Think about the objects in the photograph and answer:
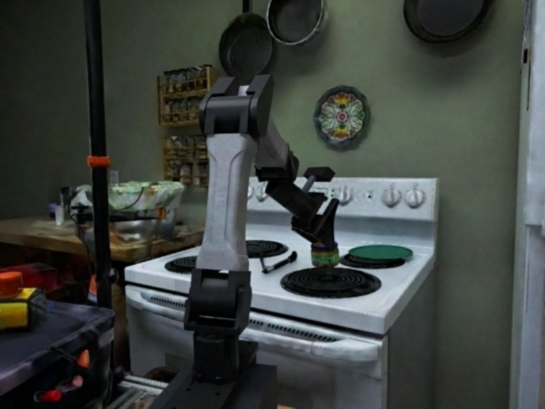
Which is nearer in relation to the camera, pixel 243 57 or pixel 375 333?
pixel 375 333

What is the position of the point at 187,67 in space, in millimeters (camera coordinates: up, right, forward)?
(636, -393, 1826)

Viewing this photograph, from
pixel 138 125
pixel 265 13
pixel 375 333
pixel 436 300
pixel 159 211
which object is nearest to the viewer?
pixel 375 333

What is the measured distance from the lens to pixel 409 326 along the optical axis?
967 millimetres

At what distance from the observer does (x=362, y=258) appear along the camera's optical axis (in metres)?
1.172

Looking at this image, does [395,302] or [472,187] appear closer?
[395,302]

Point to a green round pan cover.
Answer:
(382, 251)

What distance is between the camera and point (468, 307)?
132.2 cm

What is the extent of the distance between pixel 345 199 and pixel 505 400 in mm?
840

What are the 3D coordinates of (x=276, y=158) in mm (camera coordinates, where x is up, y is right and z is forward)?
(89, 8, 765)

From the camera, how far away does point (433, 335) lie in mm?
1312

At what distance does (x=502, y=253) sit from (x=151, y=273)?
3.536ft

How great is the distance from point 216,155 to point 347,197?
846mm

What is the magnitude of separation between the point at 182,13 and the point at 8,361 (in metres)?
1.675

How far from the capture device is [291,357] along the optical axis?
87.4 centimetres

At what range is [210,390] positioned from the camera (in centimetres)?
50.8

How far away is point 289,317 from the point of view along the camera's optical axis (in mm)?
881

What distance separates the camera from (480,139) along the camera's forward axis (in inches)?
49.32
